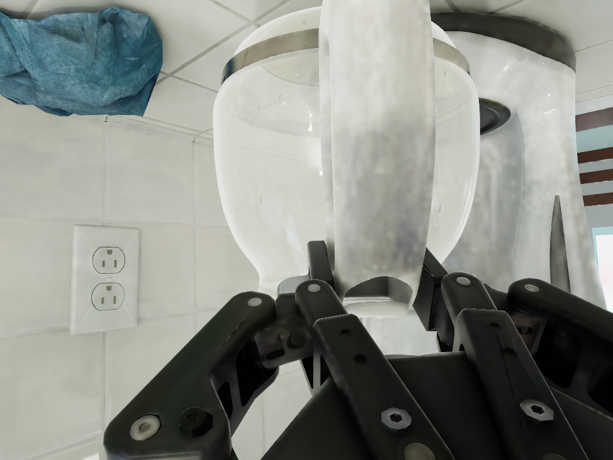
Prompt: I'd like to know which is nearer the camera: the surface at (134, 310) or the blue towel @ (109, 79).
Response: The blue towel @ (109, 79).

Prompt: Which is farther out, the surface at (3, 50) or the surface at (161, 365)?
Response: The surface at (161, 365).

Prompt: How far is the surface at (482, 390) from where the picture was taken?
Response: About 8.3 cm.

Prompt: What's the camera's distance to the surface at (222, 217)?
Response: About 56.1 cm.

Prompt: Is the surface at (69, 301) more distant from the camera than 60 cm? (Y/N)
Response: N.

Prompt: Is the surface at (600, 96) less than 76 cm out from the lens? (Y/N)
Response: Y.

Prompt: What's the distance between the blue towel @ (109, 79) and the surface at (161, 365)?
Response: About 33.2 cm.

